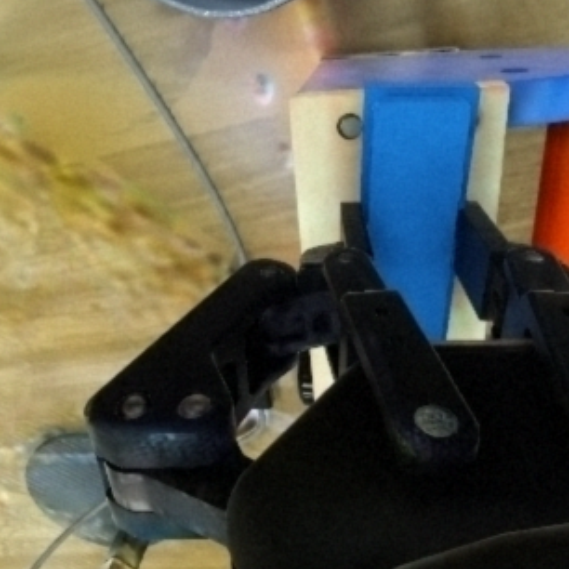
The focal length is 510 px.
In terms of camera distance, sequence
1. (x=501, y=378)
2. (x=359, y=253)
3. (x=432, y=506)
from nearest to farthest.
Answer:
(x=432, y=506)
(x=501, y=378)
(x=359, y=253)

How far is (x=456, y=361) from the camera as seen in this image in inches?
3.68

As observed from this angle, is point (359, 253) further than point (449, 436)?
Yes

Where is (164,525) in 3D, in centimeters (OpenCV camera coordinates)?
(-2.0, 4.1, 9.0)

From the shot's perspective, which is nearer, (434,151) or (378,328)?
(378,328)

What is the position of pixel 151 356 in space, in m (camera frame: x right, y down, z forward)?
(-0.024, 0.013, 0.093)

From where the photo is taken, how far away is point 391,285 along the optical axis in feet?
0.543

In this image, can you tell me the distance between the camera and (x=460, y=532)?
0.065 meters

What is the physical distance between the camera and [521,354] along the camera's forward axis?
0.309ft

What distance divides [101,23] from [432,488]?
29.1cm

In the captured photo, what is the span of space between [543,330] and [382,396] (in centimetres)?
3.4

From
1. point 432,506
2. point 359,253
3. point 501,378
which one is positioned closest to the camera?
point 432,506

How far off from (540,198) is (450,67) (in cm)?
7.4

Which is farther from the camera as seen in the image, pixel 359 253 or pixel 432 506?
pixel 359 253

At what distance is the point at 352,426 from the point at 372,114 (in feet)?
0.301

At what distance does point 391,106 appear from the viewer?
13.7 centimetres

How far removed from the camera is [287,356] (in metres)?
0.127

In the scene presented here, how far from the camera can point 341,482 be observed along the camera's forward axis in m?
0.072

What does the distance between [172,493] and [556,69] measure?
183 mm

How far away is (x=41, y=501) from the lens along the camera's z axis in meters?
0.501

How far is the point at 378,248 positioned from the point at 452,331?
6.4 cm

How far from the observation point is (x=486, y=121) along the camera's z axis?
0.160 metres

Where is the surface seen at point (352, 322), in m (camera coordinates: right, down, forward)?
(0.013, 0.007, 0.095)
